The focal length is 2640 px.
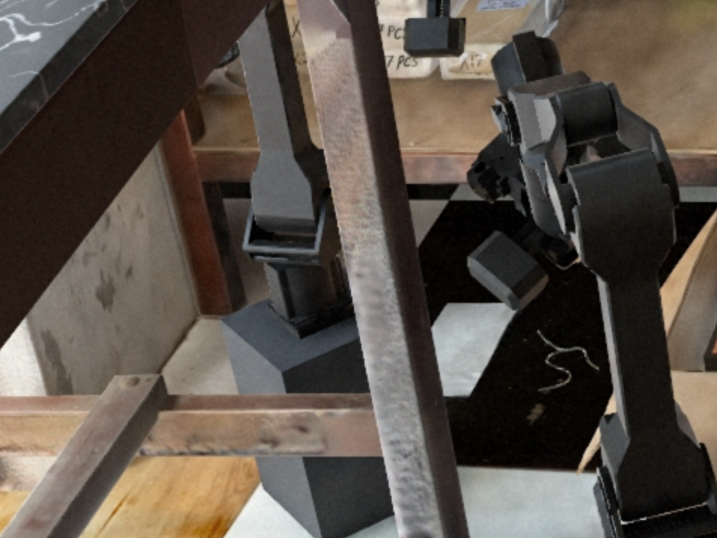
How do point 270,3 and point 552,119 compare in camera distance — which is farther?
point 270,3

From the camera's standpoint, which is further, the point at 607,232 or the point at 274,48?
the point at 274,48

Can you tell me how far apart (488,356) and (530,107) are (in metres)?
0.82

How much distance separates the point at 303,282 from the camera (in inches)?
99.21

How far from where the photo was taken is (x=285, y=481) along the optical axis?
2618 millimetres

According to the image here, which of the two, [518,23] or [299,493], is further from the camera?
[518,23]

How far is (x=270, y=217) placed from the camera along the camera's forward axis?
251.7cm

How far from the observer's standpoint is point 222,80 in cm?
303.7

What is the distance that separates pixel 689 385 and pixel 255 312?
45.7cm

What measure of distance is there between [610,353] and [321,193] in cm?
61.7

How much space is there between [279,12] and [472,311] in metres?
0.60

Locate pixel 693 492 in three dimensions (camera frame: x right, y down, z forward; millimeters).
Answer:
(252, 167, 1988)

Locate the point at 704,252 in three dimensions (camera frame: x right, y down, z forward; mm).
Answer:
(335, -16, 2569)

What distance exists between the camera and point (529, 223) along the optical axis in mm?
2242

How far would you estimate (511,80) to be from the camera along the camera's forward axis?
2.17 meters

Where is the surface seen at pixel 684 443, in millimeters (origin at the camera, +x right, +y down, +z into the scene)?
(242, 130, 1969)

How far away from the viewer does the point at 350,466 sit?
2567mm

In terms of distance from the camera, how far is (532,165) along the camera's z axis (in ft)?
6.97

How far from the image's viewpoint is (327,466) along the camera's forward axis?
255.5 cm

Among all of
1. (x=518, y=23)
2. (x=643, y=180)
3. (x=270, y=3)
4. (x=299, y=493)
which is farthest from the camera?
(x=518, y=23)

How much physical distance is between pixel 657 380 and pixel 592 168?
18.8 centimetres

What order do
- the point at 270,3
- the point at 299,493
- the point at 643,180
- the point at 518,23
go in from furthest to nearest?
the point at 518,23 > the point at 299,493 > the point at 270,3 > the point at 643,180

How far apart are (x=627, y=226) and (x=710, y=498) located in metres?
0.28
